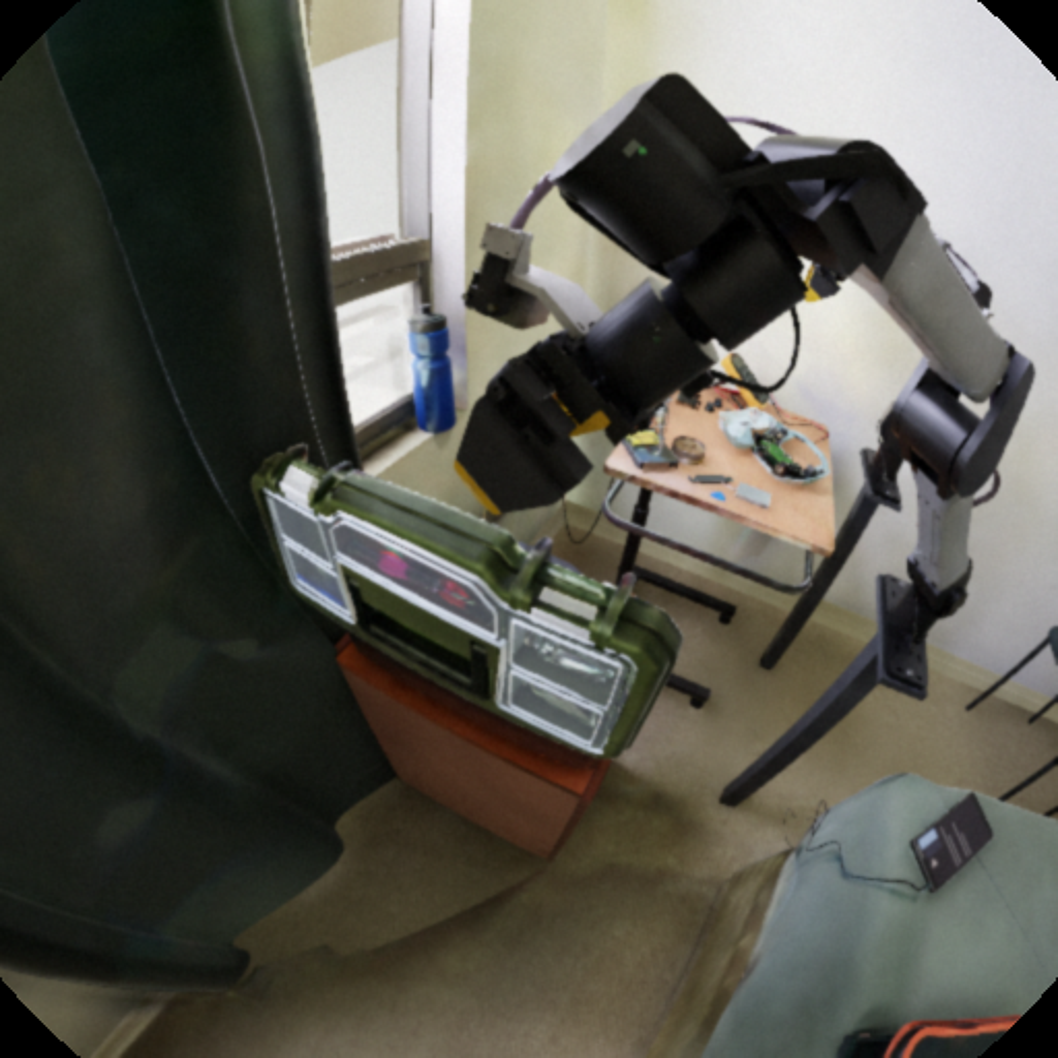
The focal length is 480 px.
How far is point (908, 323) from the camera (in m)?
0.209
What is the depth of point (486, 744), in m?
0.555
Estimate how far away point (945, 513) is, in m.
0.318
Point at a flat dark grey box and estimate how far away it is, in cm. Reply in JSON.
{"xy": [947, 854], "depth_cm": 33.7}
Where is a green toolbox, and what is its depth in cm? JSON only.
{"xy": [546, 631], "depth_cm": 31.1}
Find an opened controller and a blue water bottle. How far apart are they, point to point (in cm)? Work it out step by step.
Opened controller: at (778, 468), depth ≈ 76.6 cm
Blue water bottle: at (432, 352), depth ≈ 74.5 cm
Gap in the image plane ≈ 62.9 cm
Depth gap = 76.6 − 74.5 = 2.1 cm
Straight-line distance = √(gap in the image plane² + depth gap²) = √(62.9² + 2.1²) = 62.9 cm
